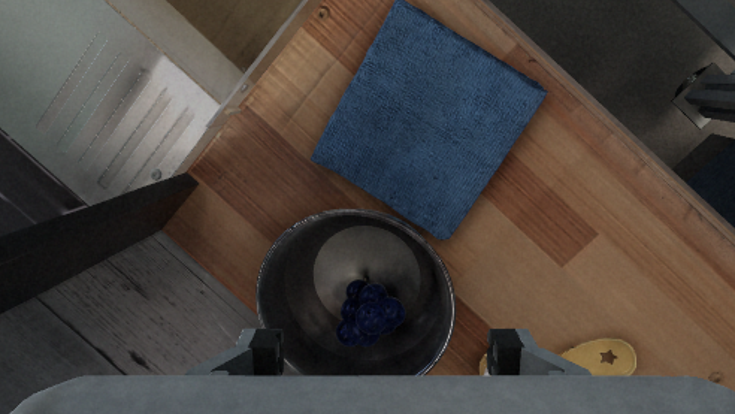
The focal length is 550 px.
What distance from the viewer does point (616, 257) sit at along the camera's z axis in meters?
0.336

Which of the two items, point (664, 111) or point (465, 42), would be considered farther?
point (664, 111)

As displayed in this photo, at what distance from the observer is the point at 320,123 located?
345 mm

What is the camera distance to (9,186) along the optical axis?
0.327 meters

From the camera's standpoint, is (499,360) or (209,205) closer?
(499,360)

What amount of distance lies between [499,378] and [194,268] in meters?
0.263

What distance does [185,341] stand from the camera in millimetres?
314

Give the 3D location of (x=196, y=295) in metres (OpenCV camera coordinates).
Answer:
(-0.109, 0.056, 0.352)

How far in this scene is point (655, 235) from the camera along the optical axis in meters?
0.329

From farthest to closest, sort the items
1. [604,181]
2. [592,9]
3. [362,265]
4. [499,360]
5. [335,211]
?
[592,9]
[362,265]
[604,181]
[335,211]
[499,360]

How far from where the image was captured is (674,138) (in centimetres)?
79.4

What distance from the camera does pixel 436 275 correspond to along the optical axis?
348 mm

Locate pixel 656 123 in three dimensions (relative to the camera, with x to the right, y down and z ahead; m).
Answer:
(0.418, -0.121, 0.793)

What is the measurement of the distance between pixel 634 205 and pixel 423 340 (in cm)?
15.1

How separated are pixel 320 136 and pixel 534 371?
20.6 centimetres

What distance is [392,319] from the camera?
0.334m

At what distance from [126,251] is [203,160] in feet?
0.244
